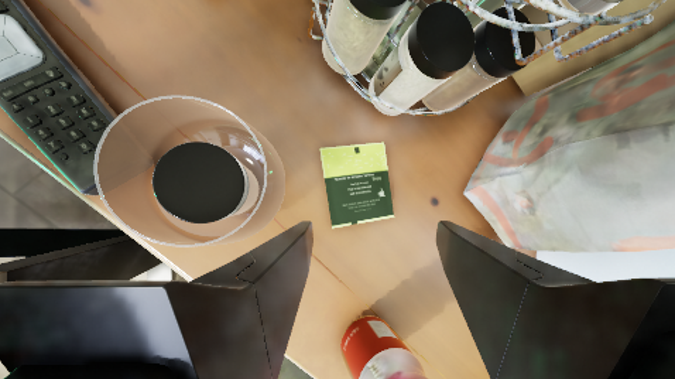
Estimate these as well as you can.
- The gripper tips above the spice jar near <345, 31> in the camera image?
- Nope.
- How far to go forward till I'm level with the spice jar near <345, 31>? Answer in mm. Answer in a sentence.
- The remaining forward travel before the fingers are even with the spice jar near <345, 31> is 116 millimetres.
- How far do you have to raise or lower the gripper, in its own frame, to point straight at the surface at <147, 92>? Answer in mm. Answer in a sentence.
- In the tool frame, the vertical correction needed to align with the surface at <147, 92> is 55 millimetres up.
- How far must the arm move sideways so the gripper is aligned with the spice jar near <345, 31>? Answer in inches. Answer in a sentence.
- Lining my fingers up with the spice jar near <345, 31> takes a sideways move of 0.6 inches to the left.
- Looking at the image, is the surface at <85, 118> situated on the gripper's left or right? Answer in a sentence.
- Relative to my fingers, the surface at <85, 118> is on my left.
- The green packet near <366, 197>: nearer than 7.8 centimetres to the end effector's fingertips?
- Nope
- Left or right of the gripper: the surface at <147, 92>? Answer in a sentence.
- Compared with the jaws, the surface at <147, 92> is off to the left.
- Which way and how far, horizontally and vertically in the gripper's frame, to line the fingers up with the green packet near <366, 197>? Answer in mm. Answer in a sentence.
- To line the gripper up with the green packet near <366, 197> in its own frame, it should move 2 millimetres to the right and 38 millimetres down.
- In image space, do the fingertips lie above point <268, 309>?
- Yep.
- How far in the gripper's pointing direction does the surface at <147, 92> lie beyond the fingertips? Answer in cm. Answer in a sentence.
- Along the gripper's pointing direction, the surface at <147, 92> lies ahead of the fingertips by 12.9 centimetres.
